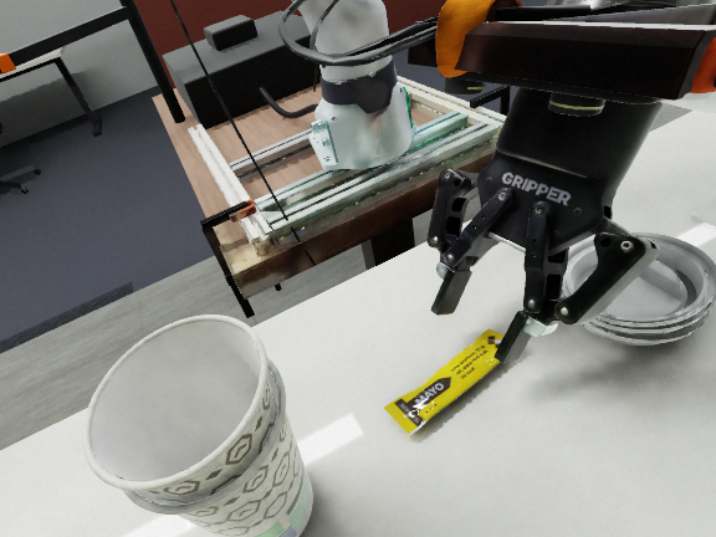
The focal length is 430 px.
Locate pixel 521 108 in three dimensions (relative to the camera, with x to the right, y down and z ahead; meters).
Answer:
(0.093, -0.092, 0.260)

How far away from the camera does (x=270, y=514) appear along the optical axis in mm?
220

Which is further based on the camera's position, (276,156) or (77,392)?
(77,392)

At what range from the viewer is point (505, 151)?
0.272 m

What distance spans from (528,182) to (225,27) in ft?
3.895

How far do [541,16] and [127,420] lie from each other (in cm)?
28.5

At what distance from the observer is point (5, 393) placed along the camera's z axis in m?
1.574

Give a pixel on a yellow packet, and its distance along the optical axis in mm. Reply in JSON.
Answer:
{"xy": [426, 395], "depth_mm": 312}

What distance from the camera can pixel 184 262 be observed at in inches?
79.16

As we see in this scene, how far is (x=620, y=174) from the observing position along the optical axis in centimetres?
25.7

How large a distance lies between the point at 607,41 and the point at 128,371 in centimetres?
25.5

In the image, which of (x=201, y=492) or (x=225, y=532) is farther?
(x=225, y=532)

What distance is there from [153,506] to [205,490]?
2.4 cm

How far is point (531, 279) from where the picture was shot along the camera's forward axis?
0.911 ft

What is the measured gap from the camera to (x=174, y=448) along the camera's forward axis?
0.240 m

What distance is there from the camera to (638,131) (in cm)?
24.6

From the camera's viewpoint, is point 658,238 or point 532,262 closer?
point 532,262

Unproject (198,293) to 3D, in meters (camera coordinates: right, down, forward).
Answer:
(-0.704, 0.111, 1.812)
